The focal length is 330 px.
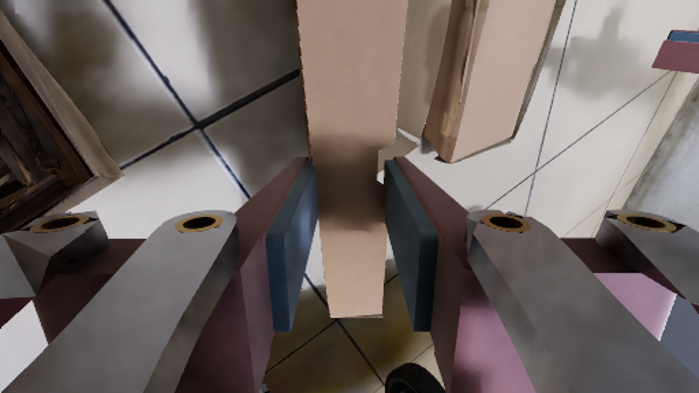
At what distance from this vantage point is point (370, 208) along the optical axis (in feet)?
0.351

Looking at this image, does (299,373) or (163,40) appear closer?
(163,40)

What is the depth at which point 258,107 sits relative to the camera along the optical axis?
236 mm

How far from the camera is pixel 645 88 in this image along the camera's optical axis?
60.8cm

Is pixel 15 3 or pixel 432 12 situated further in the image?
pixel 432 12

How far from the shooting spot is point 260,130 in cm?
24.6

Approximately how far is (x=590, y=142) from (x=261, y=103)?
0.637 m

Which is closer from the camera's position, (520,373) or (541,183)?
(520,373)

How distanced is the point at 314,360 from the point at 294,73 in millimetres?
435

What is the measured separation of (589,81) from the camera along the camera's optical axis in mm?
478

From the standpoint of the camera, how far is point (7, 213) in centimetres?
10.2

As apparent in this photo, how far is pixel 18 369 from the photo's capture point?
0.816 ft

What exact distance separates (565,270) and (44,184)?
140 mm

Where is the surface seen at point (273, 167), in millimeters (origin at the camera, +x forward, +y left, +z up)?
(271, 62, 24)

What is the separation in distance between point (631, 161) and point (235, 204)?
989 millimetres

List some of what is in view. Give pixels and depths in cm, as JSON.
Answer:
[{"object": "open cardboard box", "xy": [348, 73], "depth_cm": 8.1}]

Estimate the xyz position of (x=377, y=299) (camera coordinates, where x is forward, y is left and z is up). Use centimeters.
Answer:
(14.6, -1.2, -4.6)

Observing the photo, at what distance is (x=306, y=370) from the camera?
50.9 centimetres
